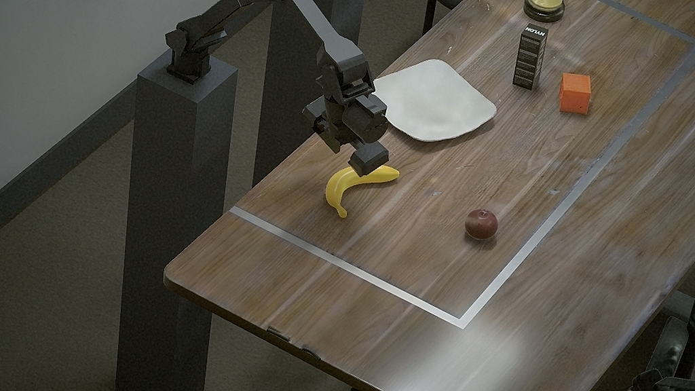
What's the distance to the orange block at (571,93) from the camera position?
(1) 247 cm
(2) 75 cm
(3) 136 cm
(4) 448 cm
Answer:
4
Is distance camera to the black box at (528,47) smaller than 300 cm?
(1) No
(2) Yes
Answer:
1
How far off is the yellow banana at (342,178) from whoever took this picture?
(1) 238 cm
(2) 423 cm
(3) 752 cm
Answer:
2
